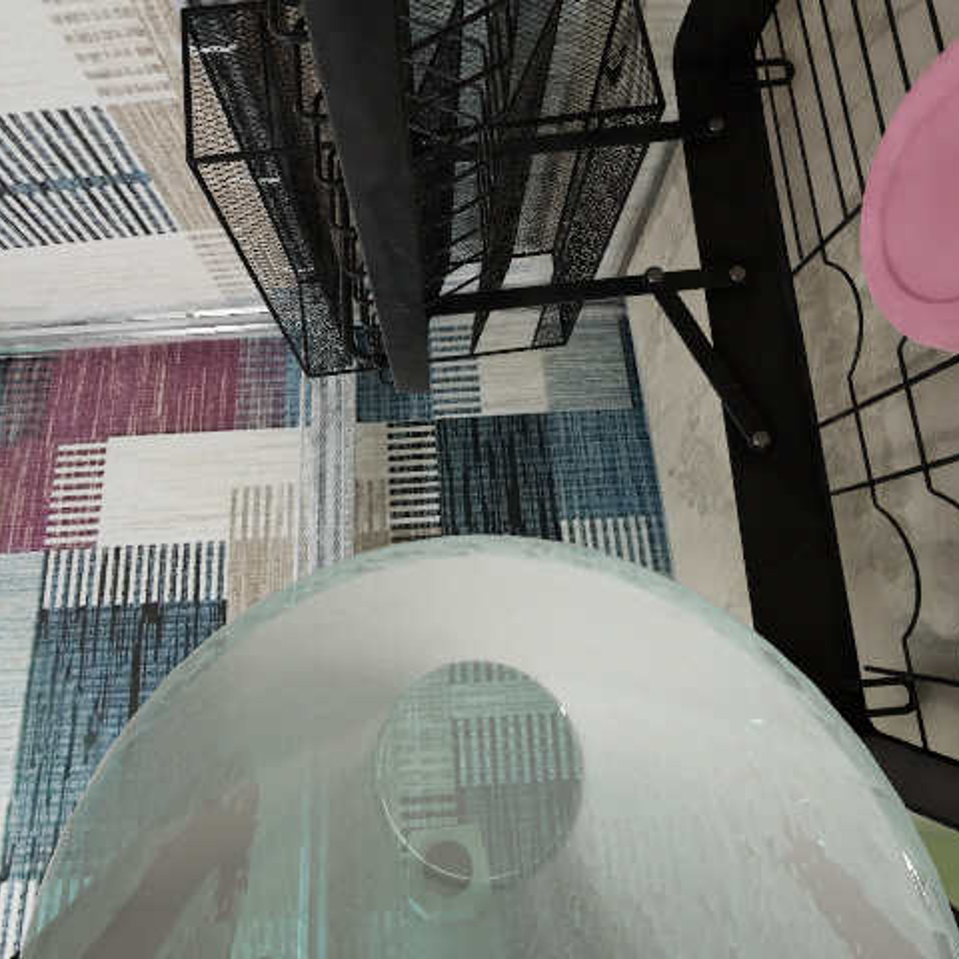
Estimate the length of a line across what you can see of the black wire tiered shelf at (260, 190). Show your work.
Physical size: about 33.5 cm
Endpoints: (210, 6), (312, 377)
Size in pixels = sqrt((312 - 210)^2 + (377 - 6)^2) = 385 px
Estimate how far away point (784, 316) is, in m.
0.35
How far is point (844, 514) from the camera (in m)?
0.36
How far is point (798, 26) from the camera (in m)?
0.37
